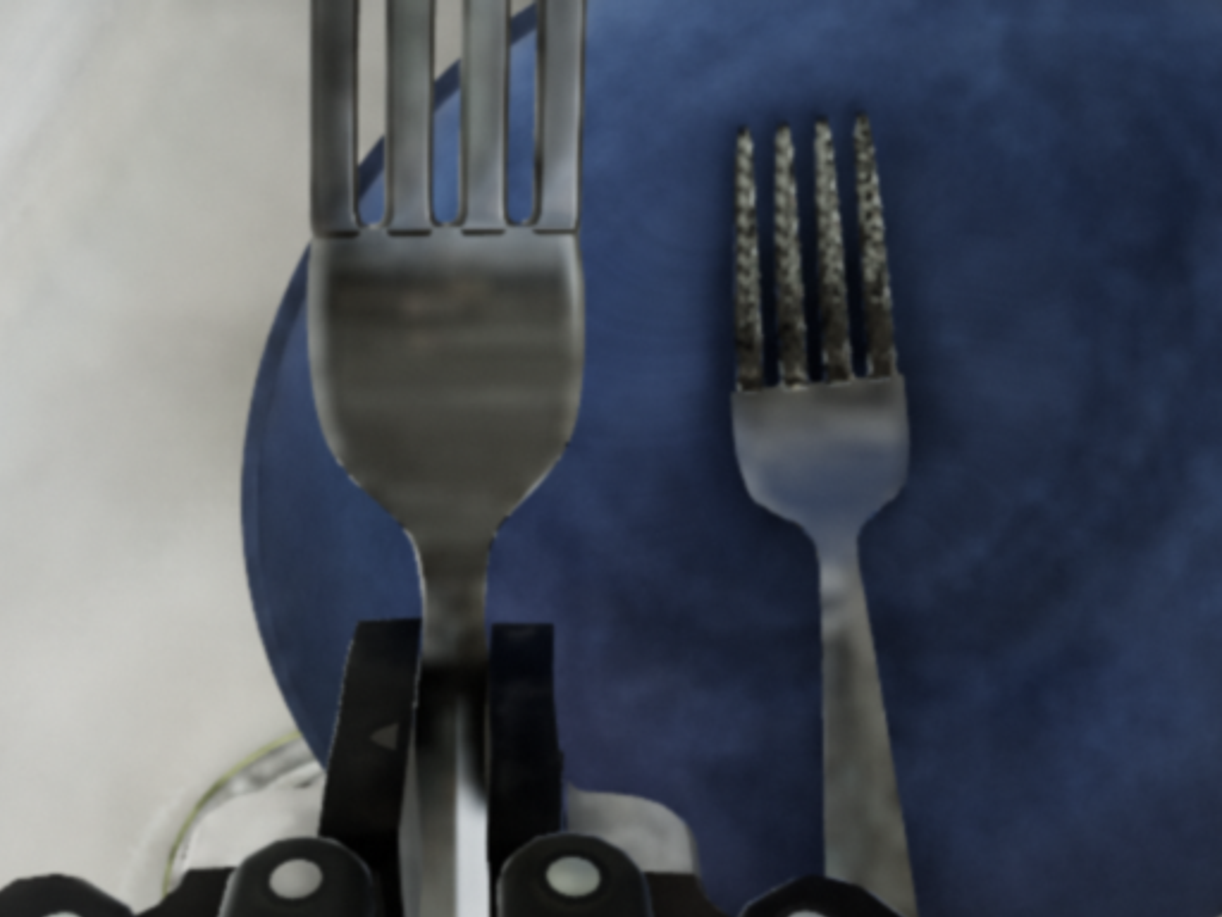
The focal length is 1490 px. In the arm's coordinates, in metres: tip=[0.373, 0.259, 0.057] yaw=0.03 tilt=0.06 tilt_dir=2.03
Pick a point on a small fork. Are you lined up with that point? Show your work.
Small fork: at (822, 447)
Going straight down, the gripper lands at: (489, 387)
Error right in the picture ≈ 0.055 m
Error up in the picture ≈ -0.006 m
Picture right, in the arm's axes = (cos(yaw), sin(yaw)) = (cos(0.03), sin(0.03)) = (1.000, 0.030)
Picture up, in the arm's axes = (-sin(yaw), cos(yaw)) = (-0.030, 1.000)
Move = error right × picture right + error up × picture up = 0.055 × (1.000, 0.030) + (-0.006) × (-0.030, 1.000) = (0.055, -0.004) m
Target = tip + move = (0.373, 0.259) + (0.055, -0.004) = (0.428, 0.255) m
Length of the move = √(0.055² + (-0.004)²) = 0.055 m
Lined up (within 0.02 m)? 0.055 ≥ 0.02, so no
